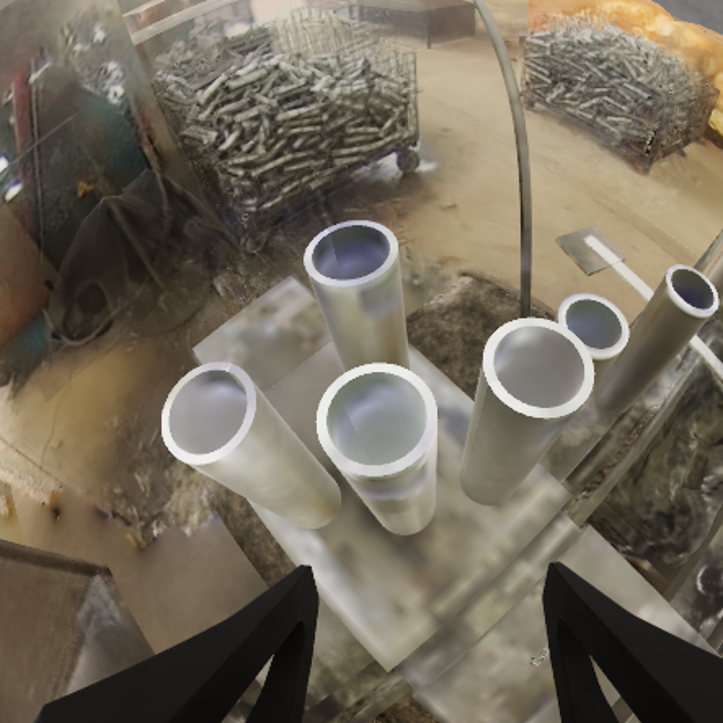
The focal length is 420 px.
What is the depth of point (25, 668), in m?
0.257
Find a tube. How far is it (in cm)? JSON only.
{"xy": [389, 410], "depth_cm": 19.3}
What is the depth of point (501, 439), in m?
0.181
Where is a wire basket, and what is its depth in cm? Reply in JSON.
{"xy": [270, 136], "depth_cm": 130.0}
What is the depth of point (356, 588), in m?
0.279
